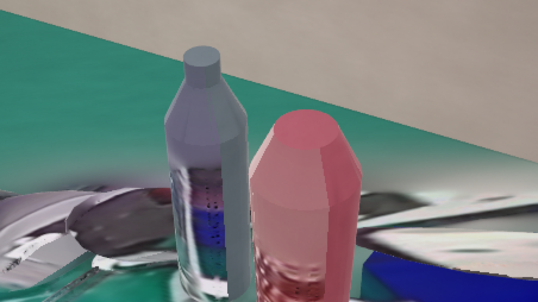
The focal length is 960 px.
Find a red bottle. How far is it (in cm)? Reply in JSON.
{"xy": [288, 206], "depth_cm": 58.8}
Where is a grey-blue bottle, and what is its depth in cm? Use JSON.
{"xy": [199, 171], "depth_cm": 75.1}
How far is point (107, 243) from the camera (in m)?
0.886
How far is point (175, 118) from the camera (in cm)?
73.9
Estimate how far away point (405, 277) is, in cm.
81.0
